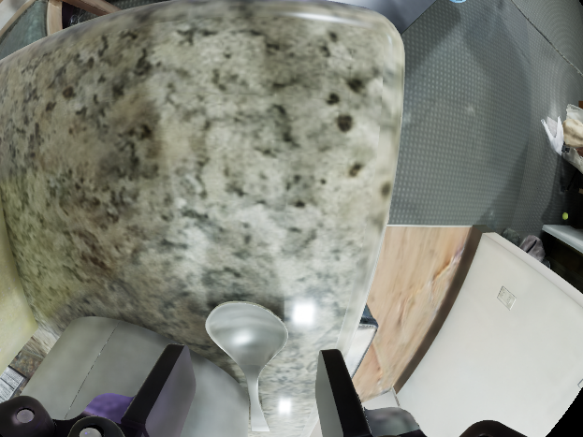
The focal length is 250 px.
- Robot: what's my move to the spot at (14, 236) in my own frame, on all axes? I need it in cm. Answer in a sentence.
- Head 14.9 cm left, 3.4 cm up and 2.2 cm forward.
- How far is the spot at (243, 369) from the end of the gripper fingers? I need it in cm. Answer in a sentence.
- That's about 4.1 cm.
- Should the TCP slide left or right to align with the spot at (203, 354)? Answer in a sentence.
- That's left.
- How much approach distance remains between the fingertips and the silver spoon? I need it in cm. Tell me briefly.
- About 3.2 cm, forward only.
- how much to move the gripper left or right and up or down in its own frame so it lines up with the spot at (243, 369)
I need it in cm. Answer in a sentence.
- The sideways and vertical offset from the gripper's axis to the spot at (243, 369) is 0.7 cm left and 2.6 cm down.
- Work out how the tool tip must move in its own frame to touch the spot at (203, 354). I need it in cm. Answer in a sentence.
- The fingertips will meet the spot at (203, 354) after a gripper-frame move of 2.9 cm left, 2.5 cm down and 3.9 cm forward.
